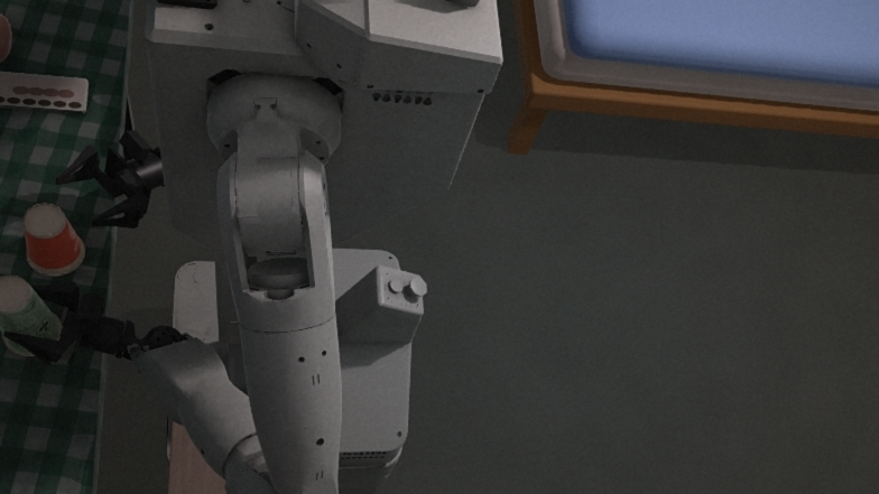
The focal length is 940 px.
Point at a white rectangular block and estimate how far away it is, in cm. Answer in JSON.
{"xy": [48, 99], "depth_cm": 167.7}
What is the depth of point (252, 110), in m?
1.06
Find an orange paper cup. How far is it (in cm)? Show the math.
Location: (43, 232)
Edge pixels: (26, 241), (79, 237)
Span in pixels = sqrt((79 - 26)**2 + (241 - 237)**2) = 53 px
Actual span ~ 8.3 cm
Depth = focal length * actual span / span in pixels = 940 * 8.3 / 53 = 147.2 cm
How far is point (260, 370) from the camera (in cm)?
110.7
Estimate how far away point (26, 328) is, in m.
1.42
